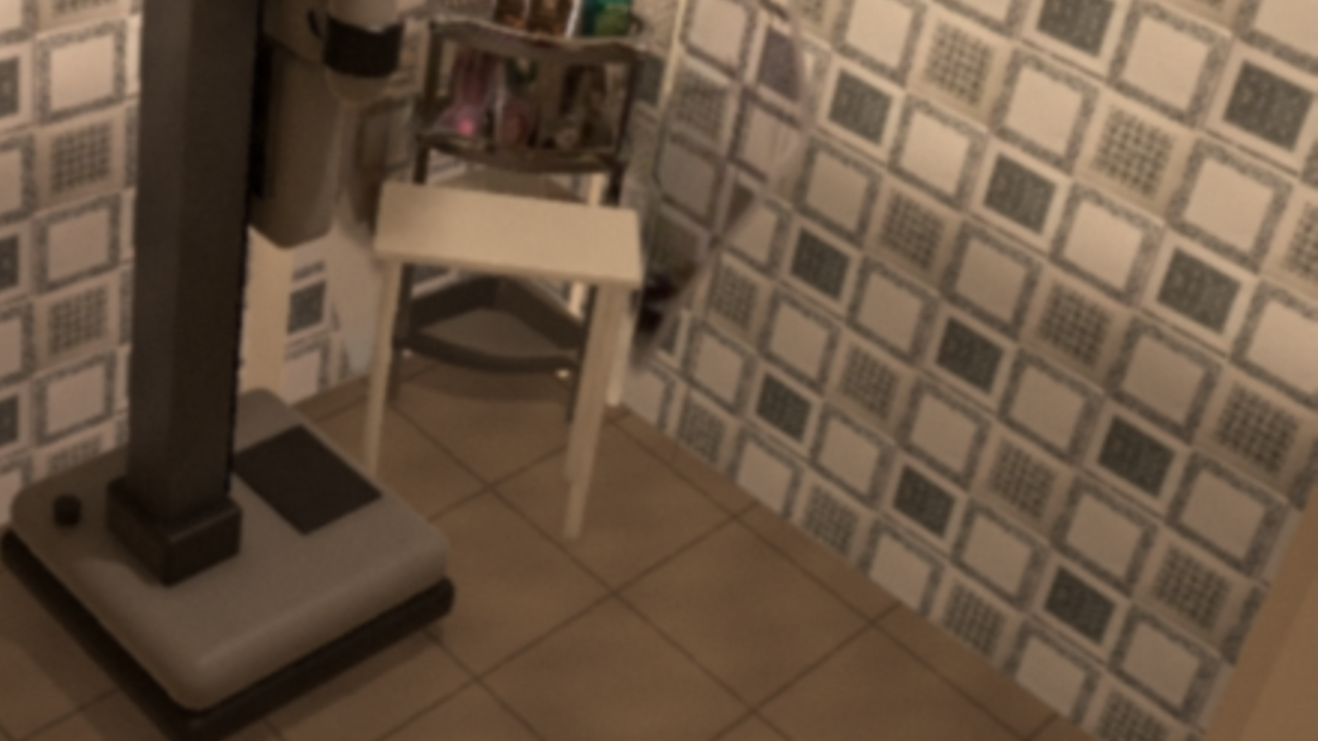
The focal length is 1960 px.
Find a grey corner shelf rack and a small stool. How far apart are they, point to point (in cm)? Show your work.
Grey corner shelf rack: at (560, 159), depth ≈ 315.7 cm
Small stool: at (584, 246), depth ≈ 295.1 cm
Gap in the image plane ≈ 13.6 cm
Depth gap = 315.7 − 295.1 = 20.6 cm
Straight-line distance = √(gap in the image plane² + depth gap²) = √(13.6² + 20.6²) = 24.7 cm
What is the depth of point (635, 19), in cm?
313.6
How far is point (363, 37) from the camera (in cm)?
227.9
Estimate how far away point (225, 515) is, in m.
2.696
